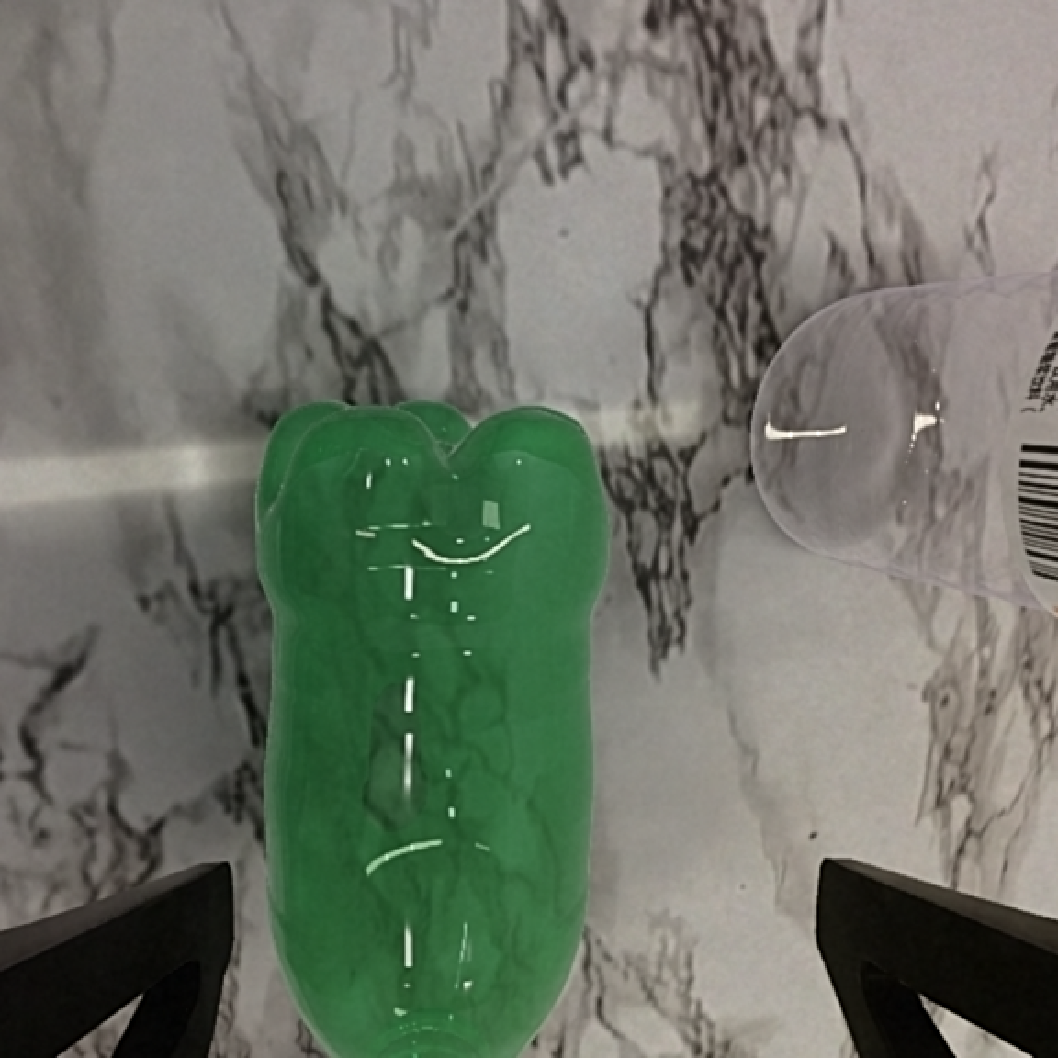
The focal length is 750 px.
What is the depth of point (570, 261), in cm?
16.8
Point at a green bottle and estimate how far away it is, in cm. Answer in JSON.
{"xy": [395, 669], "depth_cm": 11.0}
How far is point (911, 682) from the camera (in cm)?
23.1
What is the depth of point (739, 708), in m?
0.208
